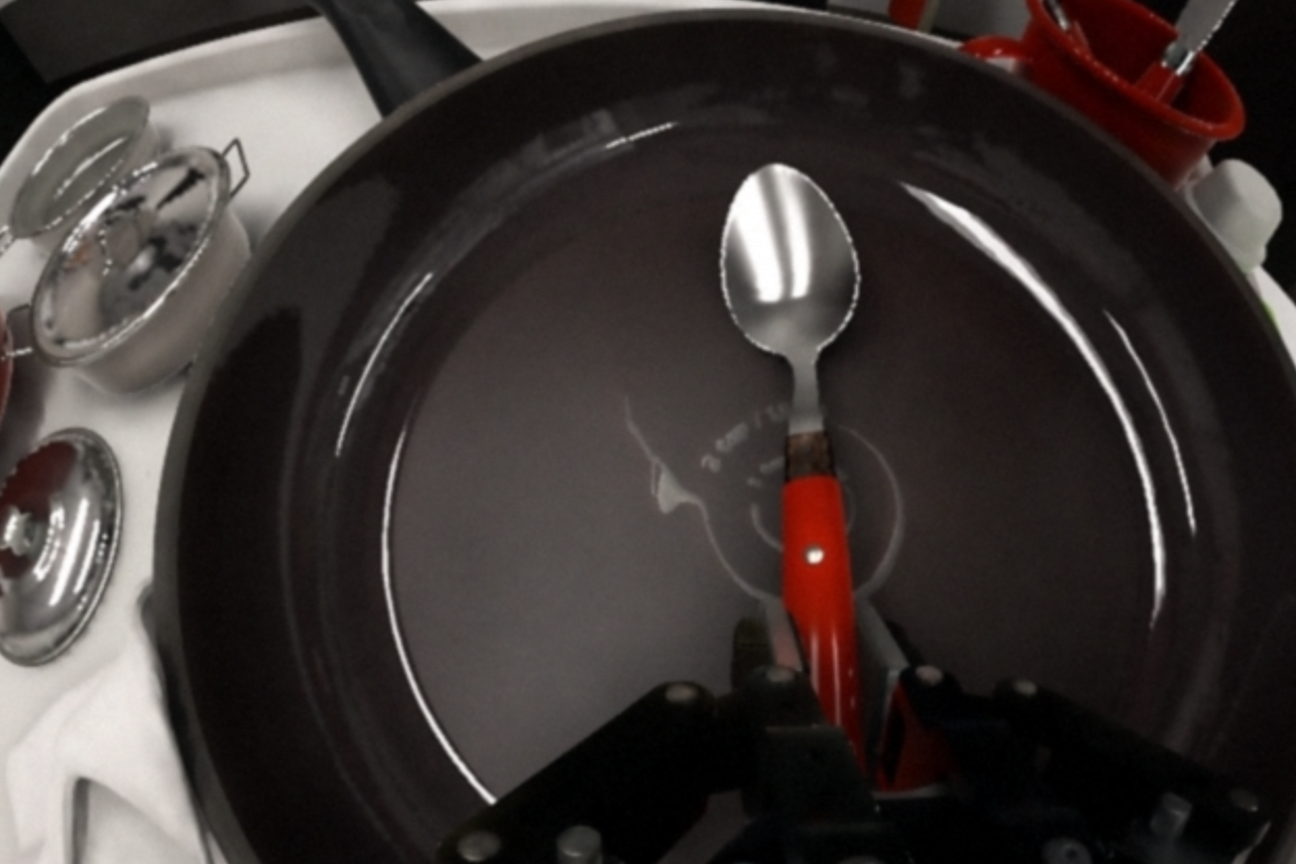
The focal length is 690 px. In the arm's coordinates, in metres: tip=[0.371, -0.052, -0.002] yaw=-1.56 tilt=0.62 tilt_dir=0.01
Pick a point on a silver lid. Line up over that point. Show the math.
Silver lid: at (55, 559)
Going straight down, the gripper lands at: (804, 639)
Offset right in the image: about -0.249 m
Offset up in the image: about 0.013 m
Image right, in the arm's axes = (cos(yaw), sin(yaw)) = (cos(-1.56), sin(-1.56)) = (0.011, -1.000)
Image up, in the arm's axes = (-sin(yaw), cos(yaw)) = (1.000, 0.011)
Move = offset right * image right + offset up * image up = -0.249 * (0.011, -1.000) + 0.013 * (1.000, 0.011) = (0.010, 0.249) m
Target = tip + move = (0.371, -0.052) + (0.010, 0.249) = (0.381, 0.197) m
Length of the move = sqrt(0.010^2 + 0.249^2) = 0.249 m
Lined up to begin with (within 0.02 m)? 0.249 >= 0.02, so no
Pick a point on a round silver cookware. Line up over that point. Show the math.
Round silver cookware: at (165, 229)
Going straight down, the gripper lands at: (804, 639)
Offset right in the image: about -0.215 m
Offset up in the image: about 0.126 m
Image right, in the arm's axes = (cos(yaw), sin(yaw)) = (cos(-1.56), sin(-1.56)) = (0.011, -1.000)
Image up, in the arm's axes = (-sin(yaw), cos(yaw)) = (1.000, 0.011)
Move = offset right * image right + offset up * image up = -0.215 * (0.011, -1.000) + 0.126 * (1.000, 0.011) = (0.124, 0.216) m
Target = tip + move = (0.371, -0.052) + (0.124, 0.216) = (0.495, 0.164) m
Length of the move = sqrt(0.124^2 + 0.216^2) = 0.249 m
Lined up to begin with (within 0.02 m)? 0.249 >= 0.02, so no
